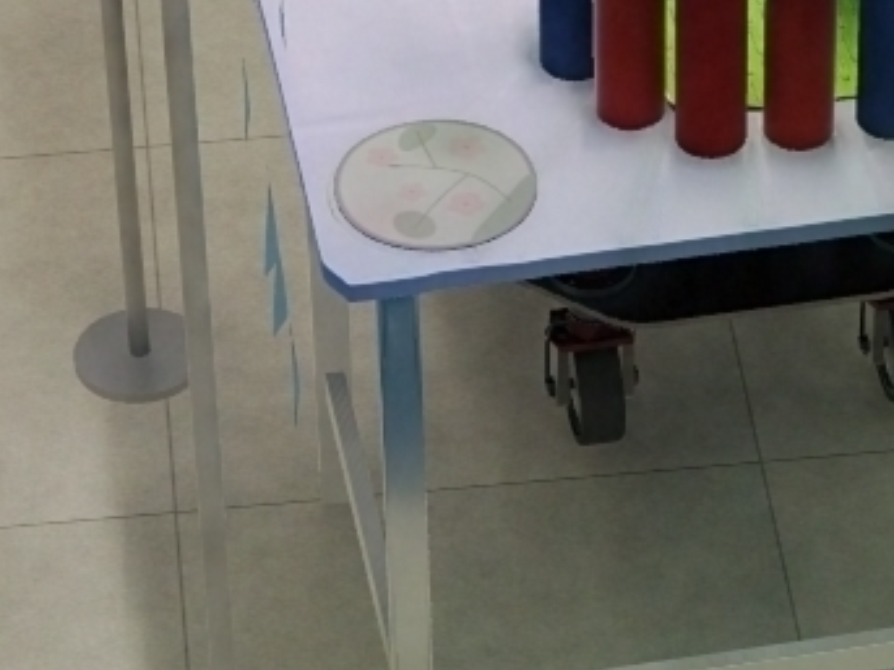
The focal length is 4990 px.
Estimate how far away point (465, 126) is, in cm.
436.8
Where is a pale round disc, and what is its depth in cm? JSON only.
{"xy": [433, 160], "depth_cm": 433.0}
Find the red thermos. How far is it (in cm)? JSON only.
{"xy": [619, 16], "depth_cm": 428.9}
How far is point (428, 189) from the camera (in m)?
4.30
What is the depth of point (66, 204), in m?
5.47
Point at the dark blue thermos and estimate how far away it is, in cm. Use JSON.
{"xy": [892, 76], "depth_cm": 430.3}
